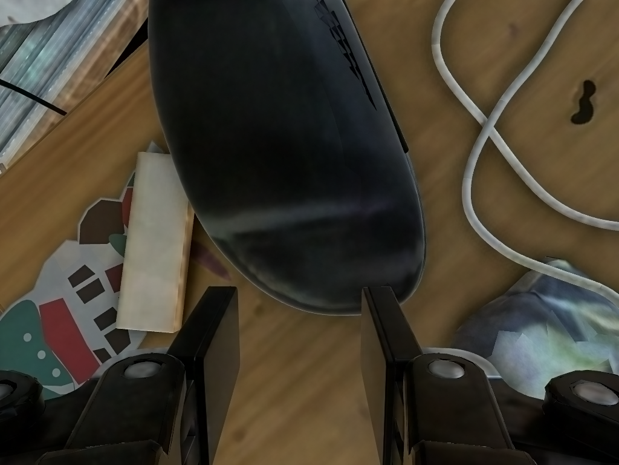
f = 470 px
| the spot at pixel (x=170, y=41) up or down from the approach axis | up |
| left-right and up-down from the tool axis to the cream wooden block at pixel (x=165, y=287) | 5.8 cm left, then 1.8 cm down |
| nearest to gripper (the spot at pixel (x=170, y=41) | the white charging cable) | the spot at pixel (x=170, y=41) |
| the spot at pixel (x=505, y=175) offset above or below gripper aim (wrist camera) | 2.6 cm up |
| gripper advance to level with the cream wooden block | 7.9 cm |
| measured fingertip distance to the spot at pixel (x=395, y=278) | 5.0 cm |
